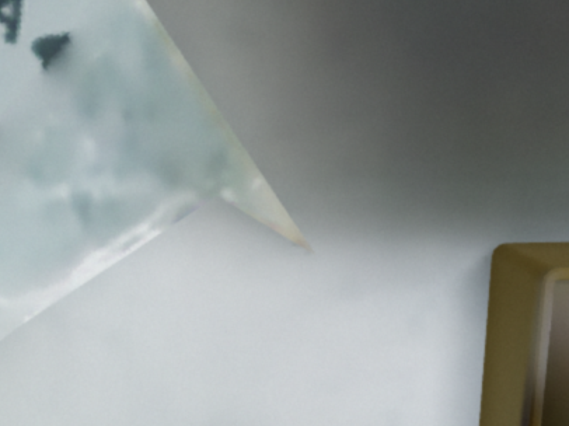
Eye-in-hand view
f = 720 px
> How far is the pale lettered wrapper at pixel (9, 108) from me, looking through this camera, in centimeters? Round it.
approximately 15 centimeters
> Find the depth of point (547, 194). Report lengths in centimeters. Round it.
approximately 17 centimeters
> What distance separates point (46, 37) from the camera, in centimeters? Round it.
approximately 15 centimeters
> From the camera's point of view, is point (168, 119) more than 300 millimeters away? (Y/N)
N
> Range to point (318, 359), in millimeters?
approximately 175 millimeters
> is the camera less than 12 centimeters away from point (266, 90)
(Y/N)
N
